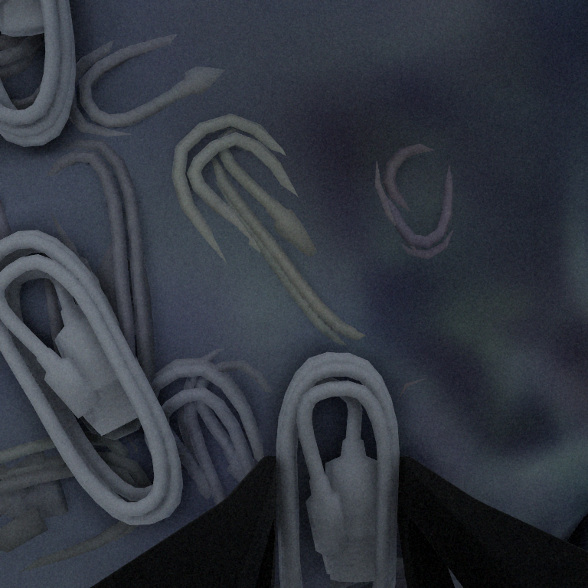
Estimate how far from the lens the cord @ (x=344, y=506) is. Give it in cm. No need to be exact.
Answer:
13 centimeters
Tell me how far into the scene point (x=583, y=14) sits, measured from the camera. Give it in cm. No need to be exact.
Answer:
15 centimeters
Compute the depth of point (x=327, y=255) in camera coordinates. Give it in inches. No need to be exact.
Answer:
6 inches
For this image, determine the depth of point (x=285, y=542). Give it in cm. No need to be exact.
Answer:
13 centimeters
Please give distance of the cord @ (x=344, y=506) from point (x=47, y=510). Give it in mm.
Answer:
76 millimeters
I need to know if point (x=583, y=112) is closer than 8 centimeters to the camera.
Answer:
no
